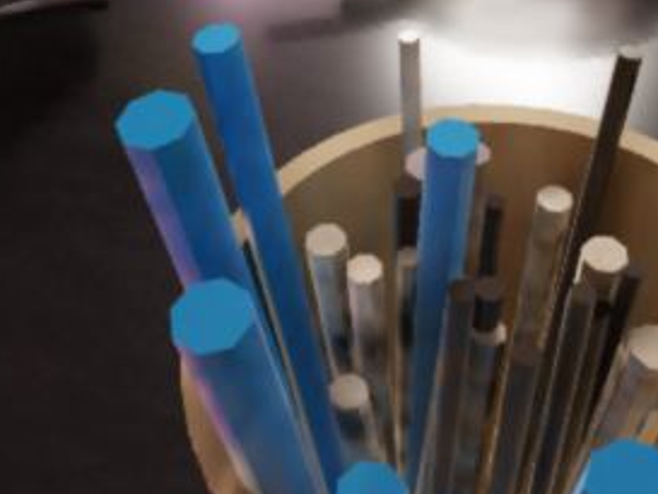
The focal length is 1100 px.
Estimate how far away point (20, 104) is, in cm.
43.8
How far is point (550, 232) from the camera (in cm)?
18.9
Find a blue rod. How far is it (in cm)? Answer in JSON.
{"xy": [206, 333], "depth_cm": 13.3}
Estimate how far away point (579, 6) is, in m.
0.460
